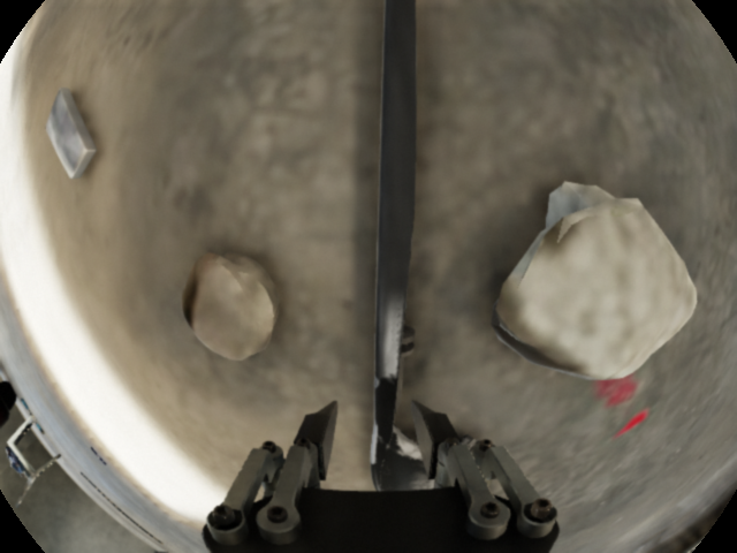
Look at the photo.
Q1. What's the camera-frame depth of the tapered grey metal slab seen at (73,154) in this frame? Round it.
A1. 16 cm

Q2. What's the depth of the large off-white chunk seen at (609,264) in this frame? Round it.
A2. 10 cm

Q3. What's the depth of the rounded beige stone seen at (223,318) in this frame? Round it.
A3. 16 cm

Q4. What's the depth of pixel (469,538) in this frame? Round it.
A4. 5 cm

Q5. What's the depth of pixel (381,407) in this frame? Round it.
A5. 18 cm

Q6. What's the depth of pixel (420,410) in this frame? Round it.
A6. 14 cm

